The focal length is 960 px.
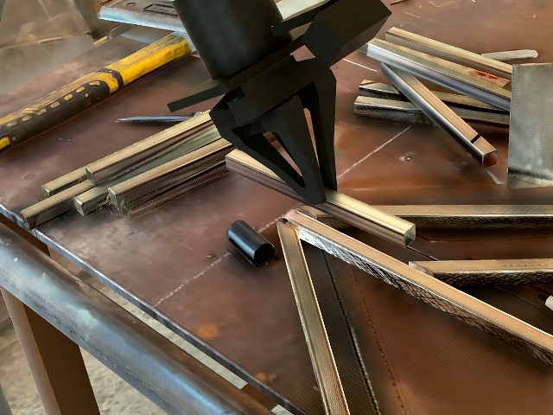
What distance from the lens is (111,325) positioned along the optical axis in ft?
2.003

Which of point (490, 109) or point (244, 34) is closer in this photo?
point (244, 34)

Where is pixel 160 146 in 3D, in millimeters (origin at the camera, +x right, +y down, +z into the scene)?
(-88, -46, 734)

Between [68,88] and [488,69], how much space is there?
35.2cm

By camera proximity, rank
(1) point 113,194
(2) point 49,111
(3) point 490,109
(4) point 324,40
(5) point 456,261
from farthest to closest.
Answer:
(2) point 49,111 → (3) point 490,109 → (1) point 113,194 → (5) point 456,261 → (4) point 324,40

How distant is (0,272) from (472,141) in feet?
1.141

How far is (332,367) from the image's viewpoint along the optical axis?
1.790 feet

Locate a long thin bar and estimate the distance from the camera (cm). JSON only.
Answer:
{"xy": [206, 124], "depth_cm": 75.0}

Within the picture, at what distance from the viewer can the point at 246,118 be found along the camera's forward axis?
0.565m

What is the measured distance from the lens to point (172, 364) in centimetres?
57.7

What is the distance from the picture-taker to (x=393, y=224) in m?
0.588

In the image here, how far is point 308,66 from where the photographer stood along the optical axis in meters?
0.591

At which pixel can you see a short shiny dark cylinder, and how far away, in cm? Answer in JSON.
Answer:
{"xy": [244, 235], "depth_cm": 64.3}

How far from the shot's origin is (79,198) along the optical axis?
0.705 m

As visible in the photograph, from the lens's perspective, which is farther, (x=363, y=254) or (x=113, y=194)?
(x=113, y=194)

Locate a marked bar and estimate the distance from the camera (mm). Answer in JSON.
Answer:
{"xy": [413, 85], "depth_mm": 761}

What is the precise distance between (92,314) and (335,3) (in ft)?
0.837

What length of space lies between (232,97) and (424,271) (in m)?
0.168

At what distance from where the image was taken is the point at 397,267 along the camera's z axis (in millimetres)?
608

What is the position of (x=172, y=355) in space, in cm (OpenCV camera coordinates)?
(-6.3, 9.0, 58.4)

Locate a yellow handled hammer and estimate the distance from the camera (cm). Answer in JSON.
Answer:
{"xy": [53, 102], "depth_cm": 80.0}

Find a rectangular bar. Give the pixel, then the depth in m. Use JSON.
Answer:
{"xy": [370, 107], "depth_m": 0.769}
